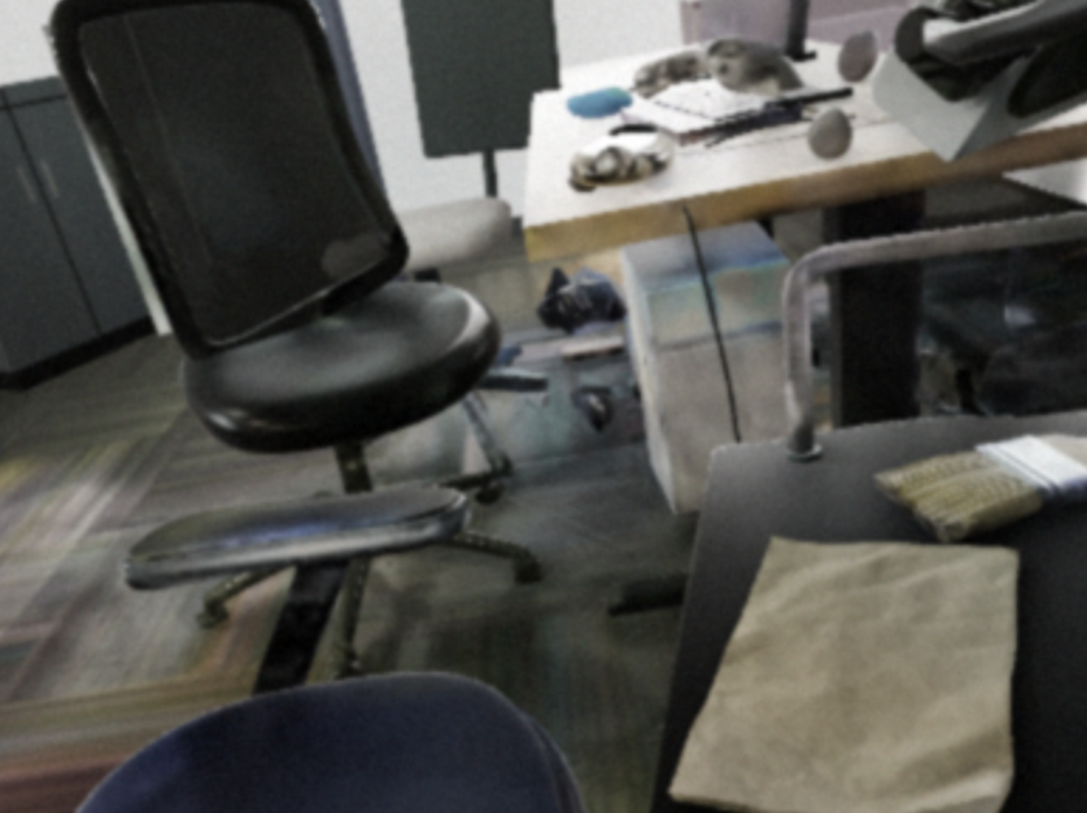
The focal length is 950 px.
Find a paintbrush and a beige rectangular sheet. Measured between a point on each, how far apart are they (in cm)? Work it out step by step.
Paintbrush: at (1012, 492), depth ≈ 43.3 cm
Beige rectangular sheet: at (927, 633), depth ≈ 37.1 cm
Offset in the image plane ≈ 8.4 cm
Depth offset = 43.3 − 37.1 = 6.2 cm
Total distance = √(offset in the image plane² + depth offset²) = √(8.4² + 6.2²) = 10.4 cm
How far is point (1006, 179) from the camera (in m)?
1.629
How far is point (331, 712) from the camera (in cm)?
71.7
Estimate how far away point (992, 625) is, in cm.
36.9
